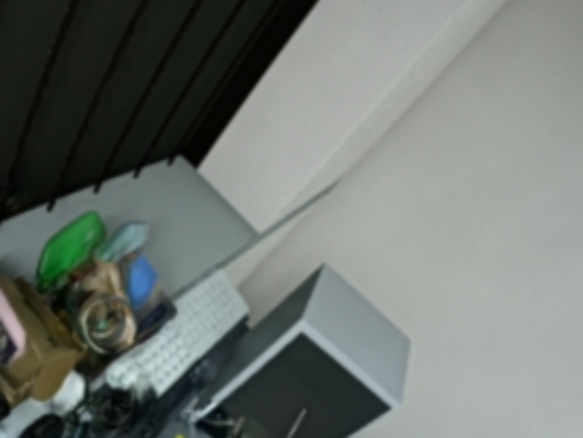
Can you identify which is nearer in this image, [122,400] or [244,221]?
[122,400]

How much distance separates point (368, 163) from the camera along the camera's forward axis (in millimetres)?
1618

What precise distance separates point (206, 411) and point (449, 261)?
1.129 m

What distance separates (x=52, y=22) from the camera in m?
0.475

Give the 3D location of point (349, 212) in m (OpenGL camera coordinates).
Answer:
(0.204, 0.025, -1.700)

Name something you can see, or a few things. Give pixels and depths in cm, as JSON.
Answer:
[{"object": "computer case", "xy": [310, 355], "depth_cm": 63.3}]

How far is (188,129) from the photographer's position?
1015mm

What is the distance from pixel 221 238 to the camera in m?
1.009

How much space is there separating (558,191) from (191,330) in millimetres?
1215

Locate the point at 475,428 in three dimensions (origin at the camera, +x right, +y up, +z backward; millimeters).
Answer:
(770, -786, -1708)

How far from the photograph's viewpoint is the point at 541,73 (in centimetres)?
129.7

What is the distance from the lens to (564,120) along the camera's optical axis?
130.6 cm

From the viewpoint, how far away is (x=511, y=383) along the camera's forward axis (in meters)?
1.599

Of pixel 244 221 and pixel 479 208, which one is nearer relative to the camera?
pixel 244 221

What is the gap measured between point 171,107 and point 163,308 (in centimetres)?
42.0

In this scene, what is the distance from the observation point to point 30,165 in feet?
2.128

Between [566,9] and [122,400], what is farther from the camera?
[566,9]

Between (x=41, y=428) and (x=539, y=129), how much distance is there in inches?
58.17
